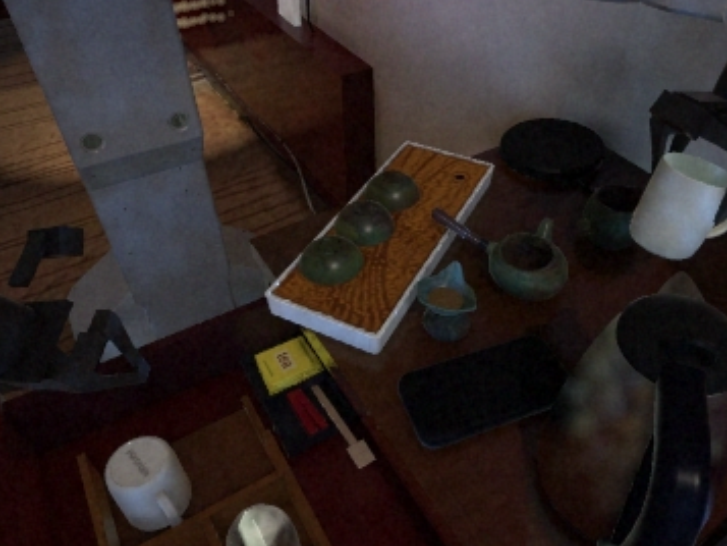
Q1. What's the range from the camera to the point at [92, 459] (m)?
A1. About 0.792 metres.

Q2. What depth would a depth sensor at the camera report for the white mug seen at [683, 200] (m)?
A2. About 0.550 metres.

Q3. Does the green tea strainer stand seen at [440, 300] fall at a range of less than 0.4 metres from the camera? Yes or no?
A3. No.

